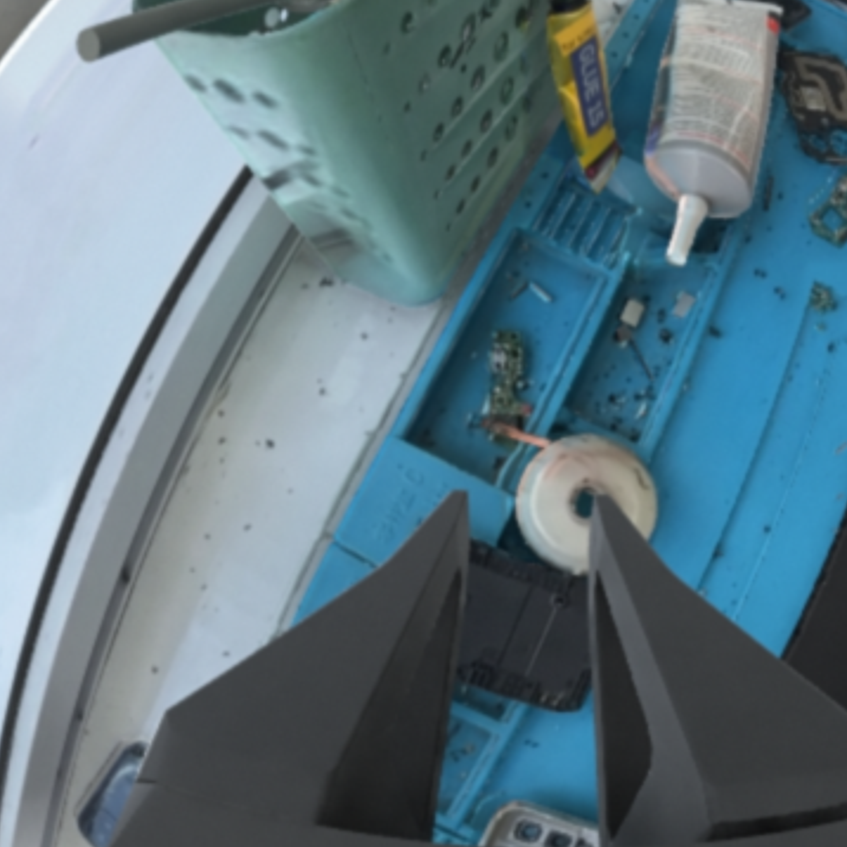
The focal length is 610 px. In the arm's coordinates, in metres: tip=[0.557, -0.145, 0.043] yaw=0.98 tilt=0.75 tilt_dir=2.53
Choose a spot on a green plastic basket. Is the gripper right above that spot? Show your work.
Green plastic basket: at (431, 188)
Spot straight below the gripper: (525, 513)
Gap right in the picture ≈ -0.033 m
Gap up in the picture ≈ 0.097 m
Picture right, in the arm's axes = (cos(yaw), sin(yaw)) = (cos(0.98), sin(0.98)) = (0.557, 0.830)
Picture up, in the arm's axes = (-sin(yaw), cos(yaw)) = (-0.830, 0.557)
Move = gap right * picture right + gap up * picture up = -0.033 * (0.557, 0.830) + 0.097 * (-0.830, 0.557) = (-0.099, 0.027) m
New position = tip + move = (0.557, -0.145) + (-0.099, 0.027) = (0.458, -0.118) m
Distance to move = sqrt((-0.099)^2 + 0.027^2) = 0.103 m
Lined up (within 0.02 m)? 0.103 >= 0.02, so no
